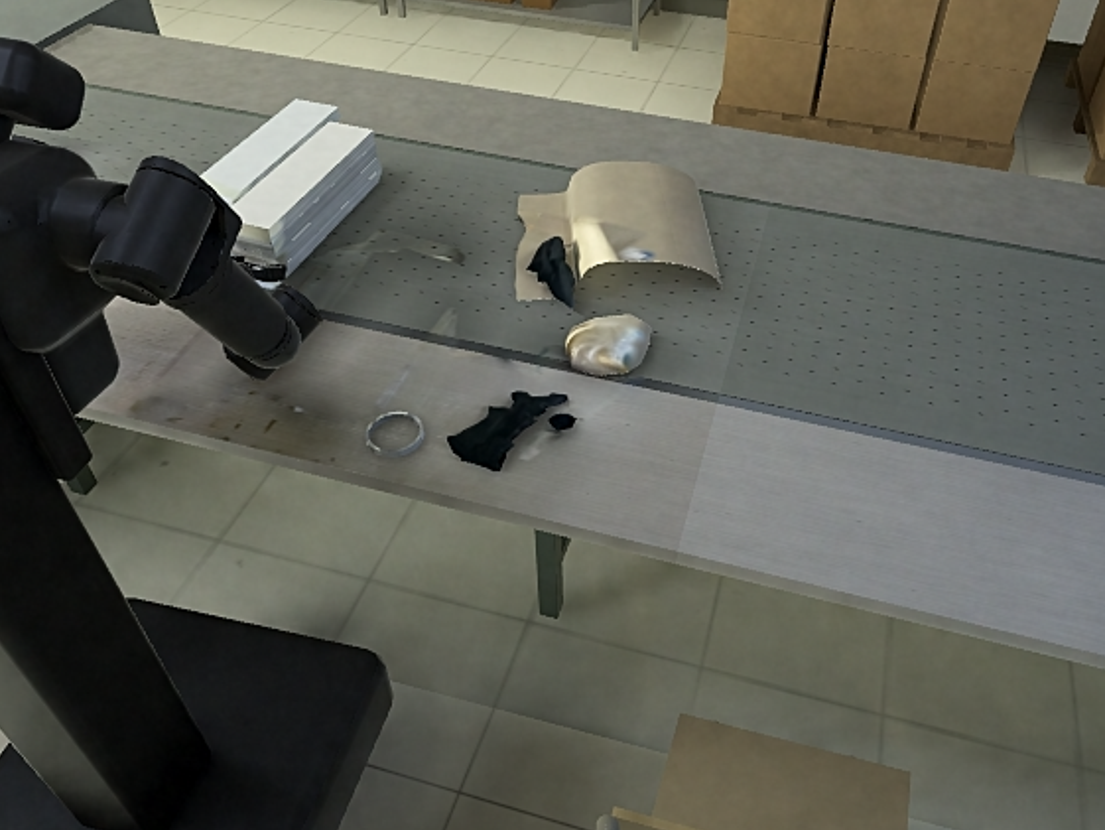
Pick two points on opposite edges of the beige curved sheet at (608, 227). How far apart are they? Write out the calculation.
Real size ~ 36.2 cm
Edge pixels: (524, 235), (704, 218)
Size in the image = sqrt((704 - 524)**2 + (235 - 218)**2) = 181 px
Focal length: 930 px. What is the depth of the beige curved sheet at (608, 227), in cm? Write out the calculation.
Distance from the camera = focal length * real size / size in the image = 930 * 36.2 / 181 = 186.0 cm
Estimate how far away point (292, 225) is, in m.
1.710
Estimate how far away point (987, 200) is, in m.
2.041
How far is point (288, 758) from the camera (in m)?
1.611
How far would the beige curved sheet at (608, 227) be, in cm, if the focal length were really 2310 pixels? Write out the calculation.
Distance from the camera = focal length * real size / size in the image = 2310 * 36.2 / 181 = 462.0 cm
